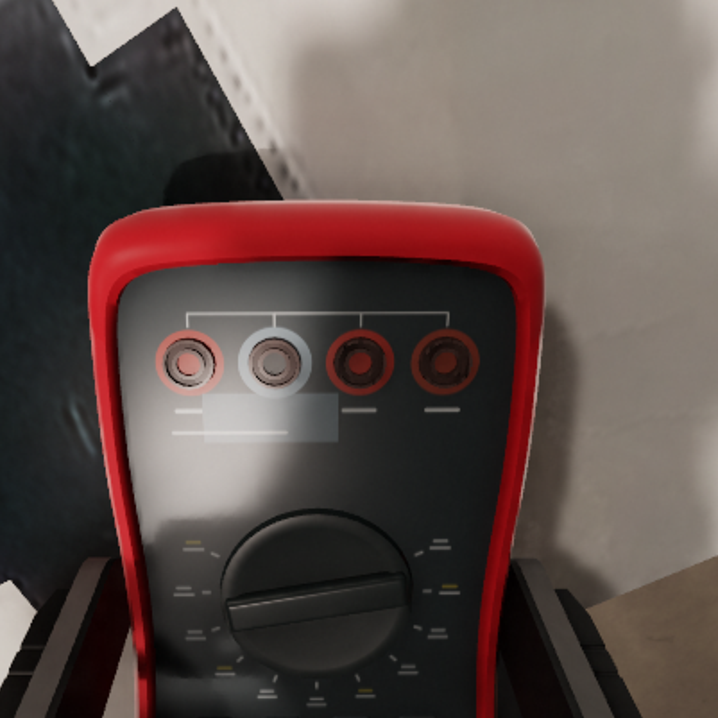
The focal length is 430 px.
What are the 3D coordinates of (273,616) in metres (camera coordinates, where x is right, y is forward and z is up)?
(-0.019, 0.092, -0.052)

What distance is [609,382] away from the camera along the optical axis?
135mm

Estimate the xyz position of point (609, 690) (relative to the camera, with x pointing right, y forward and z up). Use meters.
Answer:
(0.043, 0.090, -0.058)

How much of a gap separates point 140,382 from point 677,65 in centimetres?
14.2

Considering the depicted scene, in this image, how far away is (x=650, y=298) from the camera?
0.128m

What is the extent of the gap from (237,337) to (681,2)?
127 millimetres

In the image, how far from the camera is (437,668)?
10.5 cm

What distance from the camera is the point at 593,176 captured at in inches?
4.50

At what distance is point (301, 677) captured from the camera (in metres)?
0.100

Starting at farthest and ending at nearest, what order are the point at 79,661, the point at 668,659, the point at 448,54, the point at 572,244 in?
1. the point at 668,659
2. the point at 572,244
3. the point at 448,54
4. the point at 79,661

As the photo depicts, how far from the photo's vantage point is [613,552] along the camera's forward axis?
0.156m

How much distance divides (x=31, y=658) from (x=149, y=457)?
42mm

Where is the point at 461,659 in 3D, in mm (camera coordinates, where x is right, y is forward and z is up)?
(20, 105, -64)

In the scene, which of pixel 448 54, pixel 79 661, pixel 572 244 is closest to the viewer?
pixel 79 661

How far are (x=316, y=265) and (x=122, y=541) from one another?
66mm

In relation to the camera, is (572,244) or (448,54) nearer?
(448,54)

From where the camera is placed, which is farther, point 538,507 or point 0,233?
point 538,507

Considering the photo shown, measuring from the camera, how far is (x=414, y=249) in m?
0.075

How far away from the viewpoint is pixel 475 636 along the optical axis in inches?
4.08

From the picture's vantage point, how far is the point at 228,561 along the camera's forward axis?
0.295ft

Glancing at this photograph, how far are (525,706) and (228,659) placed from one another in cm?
6.2

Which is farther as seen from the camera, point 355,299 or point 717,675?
point 717,675
